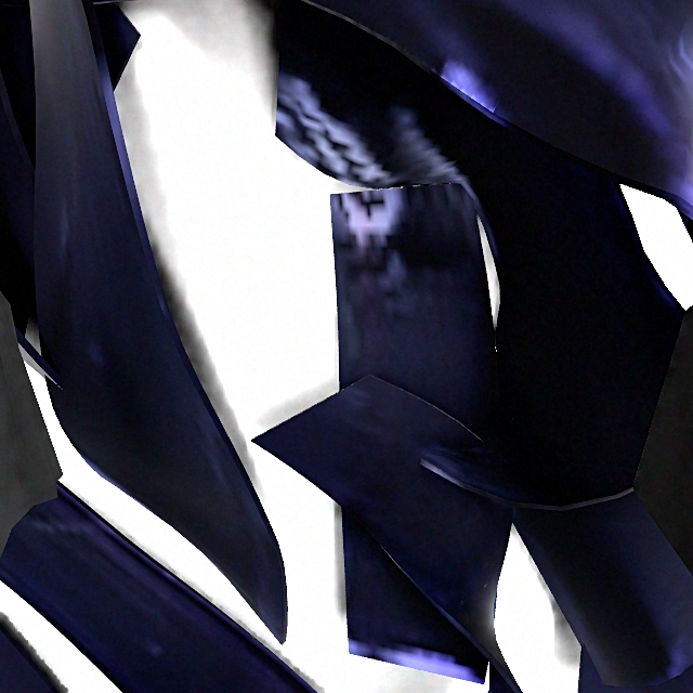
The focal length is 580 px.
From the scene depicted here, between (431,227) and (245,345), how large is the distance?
0.057 meters

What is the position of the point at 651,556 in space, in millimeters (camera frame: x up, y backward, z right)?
(-47, -130, 68)

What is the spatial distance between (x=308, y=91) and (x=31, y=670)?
0.197m

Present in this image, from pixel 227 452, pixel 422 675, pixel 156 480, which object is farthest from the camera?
pixel 422 675

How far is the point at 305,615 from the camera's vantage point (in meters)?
0.183

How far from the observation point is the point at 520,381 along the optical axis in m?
0.145

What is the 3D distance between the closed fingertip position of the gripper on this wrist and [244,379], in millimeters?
93

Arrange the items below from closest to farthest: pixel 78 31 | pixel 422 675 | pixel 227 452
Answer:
1. pixel 78 31
2. pixel 227 452
3. pixel 422 675

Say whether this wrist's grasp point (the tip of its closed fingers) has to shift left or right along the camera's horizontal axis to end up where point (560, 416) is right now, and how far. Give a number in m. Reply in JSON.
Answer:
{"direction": "right", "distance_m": 0.049}

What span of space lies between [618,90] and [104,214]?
0.083m

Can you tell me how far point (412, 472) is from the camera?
0.486ft

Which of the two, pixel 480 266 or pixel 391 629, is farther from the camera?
pixel 391 629

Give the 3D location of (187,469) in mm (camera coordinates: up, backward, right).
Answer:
(-27, -128, -35)

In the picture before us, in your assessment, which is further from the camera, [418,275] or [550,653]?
[550,653]

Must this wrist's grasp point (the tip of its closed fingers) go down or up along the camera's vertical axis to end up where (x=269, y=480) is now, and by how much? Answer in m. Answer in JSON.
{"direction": "down", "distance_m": 0.032}

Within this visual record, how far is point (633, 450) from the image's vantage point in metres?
0.120

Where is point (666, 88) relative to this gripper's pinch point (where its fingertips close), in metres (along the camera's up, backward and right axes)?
(0.039, -0.006, 0.040)

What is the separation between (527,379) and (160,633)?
134mm

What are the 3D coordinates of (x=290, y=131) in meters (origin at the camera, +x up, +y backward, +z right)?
(0.048, -0.129, -0.012)

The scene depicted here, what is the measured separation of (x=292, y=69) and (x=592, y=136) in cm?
7.1

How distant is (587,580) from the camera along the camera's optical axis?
14.4 centimetres

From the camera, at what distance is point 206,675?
0.589 feet

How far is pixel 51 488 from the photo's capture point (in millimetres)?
69

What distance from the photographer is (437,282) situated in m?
0.142

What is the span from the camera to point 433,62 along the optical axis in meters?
0.072

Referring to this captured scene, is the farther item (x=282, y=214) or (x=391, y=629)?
(x=391, y=629)

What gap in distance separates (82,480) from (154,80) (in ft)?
0.366
